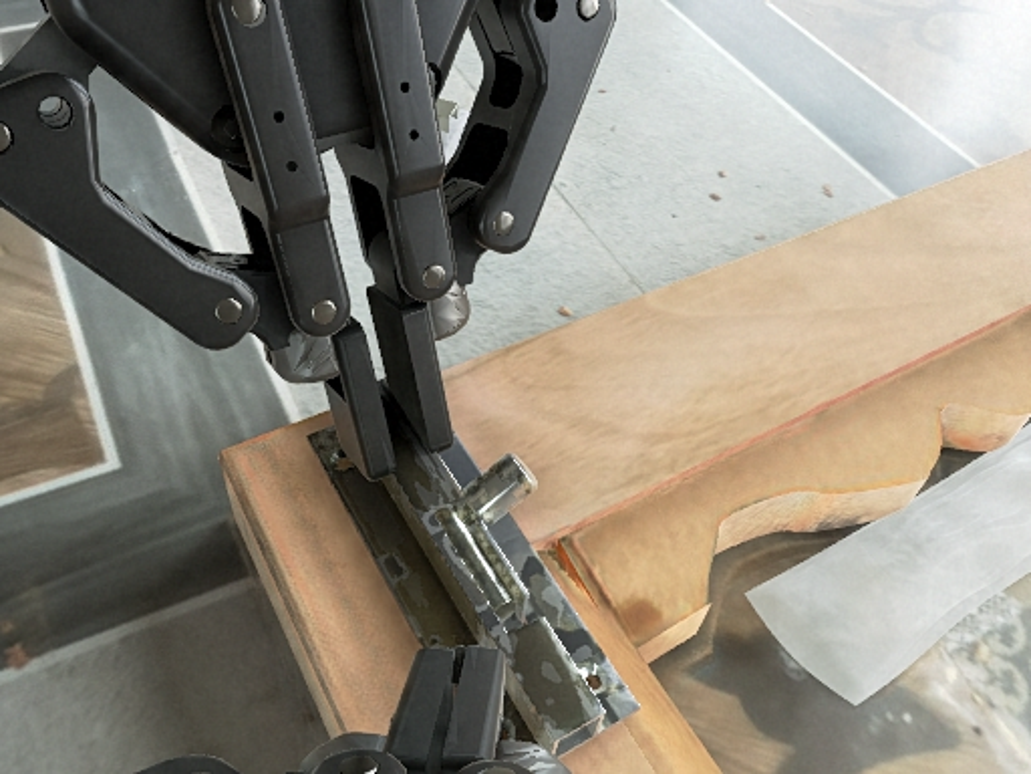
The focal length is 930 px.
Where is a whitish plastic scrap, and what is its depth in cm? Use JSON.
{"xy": [860, 601], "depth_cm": 23.6}
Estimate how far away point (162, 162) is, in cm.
34.6
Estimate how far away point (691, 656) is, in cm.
23.4
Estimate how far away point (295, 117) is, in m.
0.166
